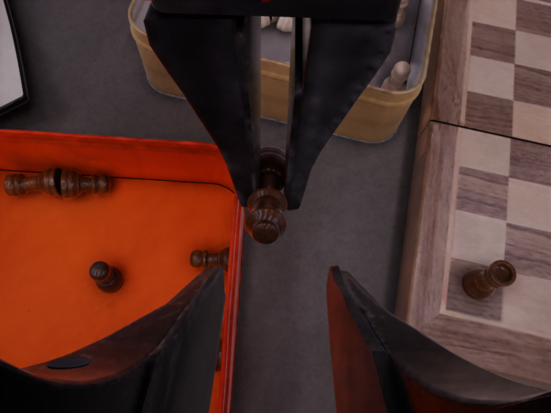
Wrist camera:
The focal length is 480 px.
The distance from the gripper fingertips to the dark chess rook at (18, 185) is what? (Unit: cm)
21.4 centimetres

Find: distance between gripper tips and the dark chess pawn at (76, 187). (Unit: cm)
19.1 centimetres

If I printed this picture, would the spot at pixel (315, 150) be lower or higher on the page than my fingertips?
higher

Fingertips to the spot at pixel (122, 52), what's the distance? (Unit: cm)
26.4 centimetres

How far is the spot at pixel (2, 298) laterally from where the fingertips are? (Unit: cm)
15.9 centimetres to the left

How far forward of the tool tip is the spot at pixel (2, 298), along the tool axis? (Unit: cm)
5.8 centimetres

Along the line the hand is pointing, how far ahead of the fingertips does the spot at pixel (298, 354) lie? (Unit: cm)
4.0 centimetres

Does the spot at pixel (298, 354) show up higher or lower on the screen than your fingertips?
lower

